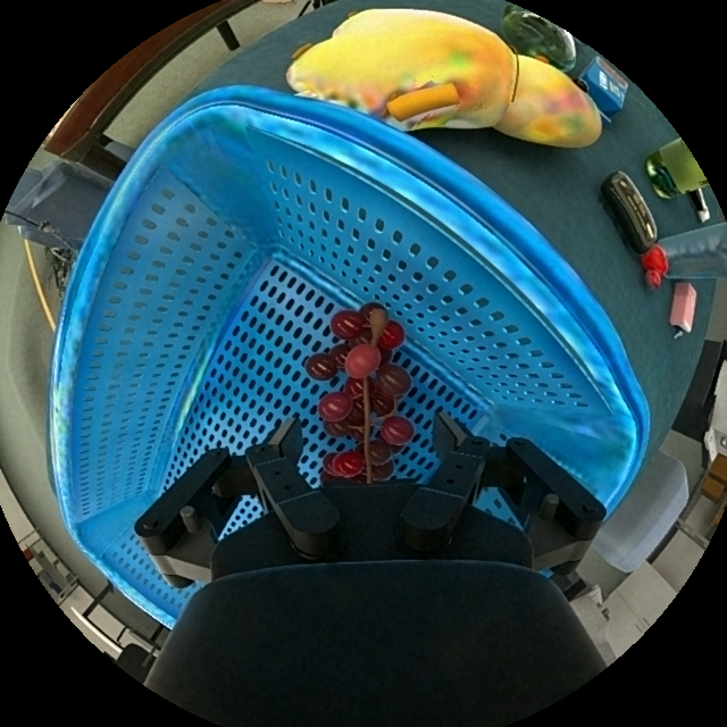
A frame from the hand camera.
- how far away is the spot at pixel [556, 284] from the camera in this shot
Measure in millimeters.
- 61 mm.
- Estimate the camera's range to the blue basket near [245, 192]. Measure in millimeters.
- 105 mm.
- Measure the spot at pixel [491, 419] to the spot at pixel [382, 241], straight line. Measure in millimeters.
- 141 mm.
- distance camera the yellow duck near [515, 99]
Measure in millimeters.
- 88 mm.
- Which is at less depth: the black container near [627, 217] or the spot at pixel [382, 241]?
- The spot at pixel [382, 241].
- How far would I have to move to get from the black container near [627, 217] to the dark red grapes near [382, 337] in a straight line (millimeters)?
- 248 mm.
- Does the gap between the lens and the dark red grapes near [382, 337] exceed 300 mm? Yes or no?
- No.
